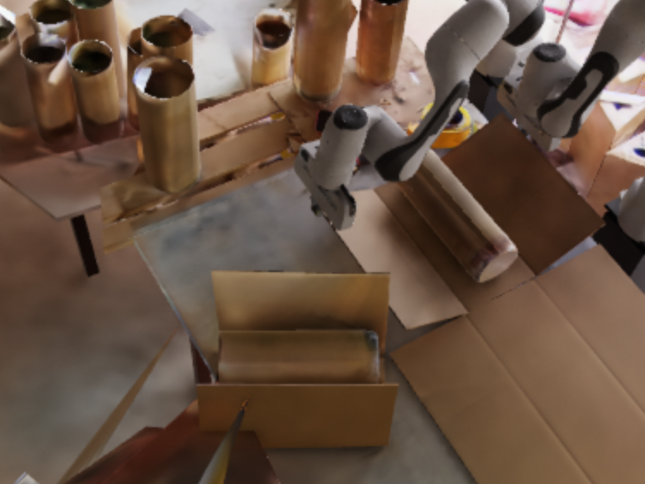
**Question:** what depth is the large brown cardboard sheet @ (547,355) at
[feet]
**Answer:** around 6.3 feet

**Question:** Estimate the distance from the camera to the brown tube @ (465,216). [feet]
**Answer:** around 6.5 feet

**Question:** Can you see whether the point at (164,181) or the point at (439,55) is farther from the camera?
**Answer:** the point at (164,181)

